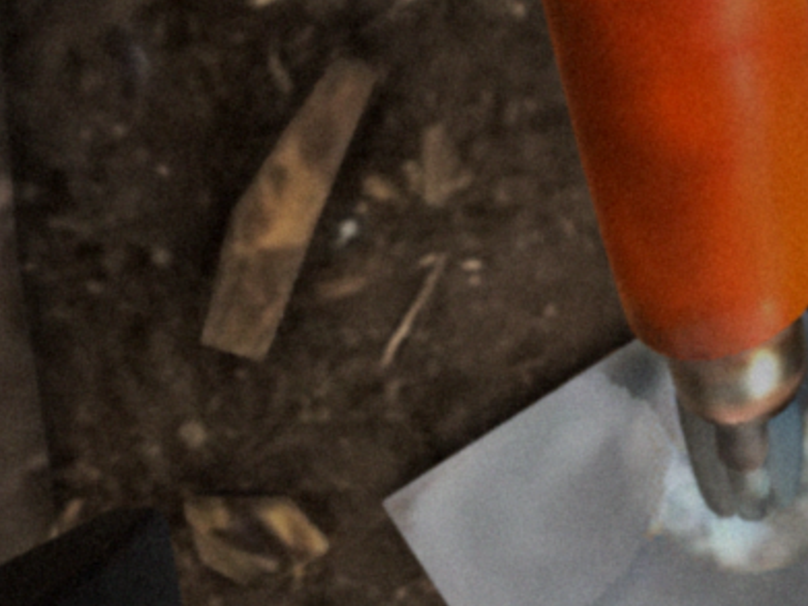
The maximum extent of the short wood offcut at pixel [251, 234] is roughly 5 centimeters.
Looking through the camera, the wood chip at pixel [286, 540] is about 24 centimeters away.
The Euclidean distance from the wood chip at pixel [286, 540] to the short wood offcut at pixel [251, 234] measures 6 centimeters.
